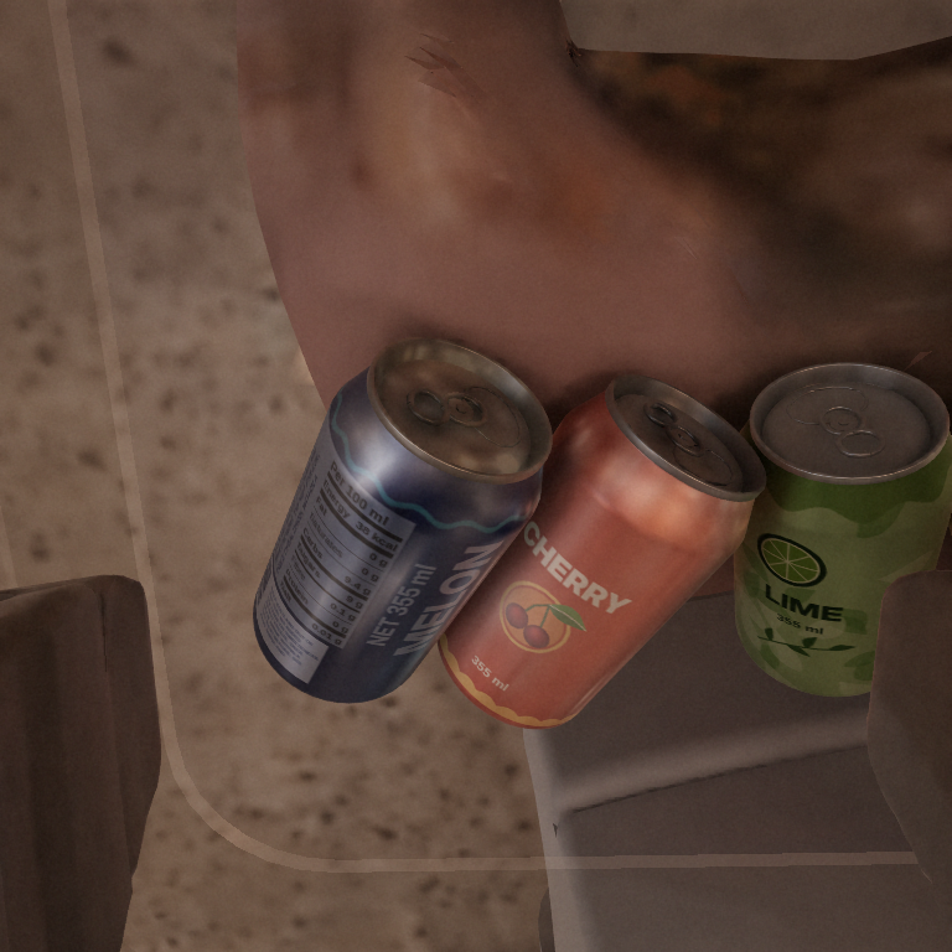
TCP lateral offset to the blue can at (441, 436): 1.4 cm left
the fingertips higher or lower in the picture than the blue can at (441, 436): Lower
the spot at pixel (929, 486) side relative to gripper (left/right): Right
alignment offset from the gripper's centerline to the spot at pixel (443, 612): 1.5 cm left, 3.8 cm down
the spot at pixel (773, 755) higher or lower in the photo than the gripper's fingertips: Lower
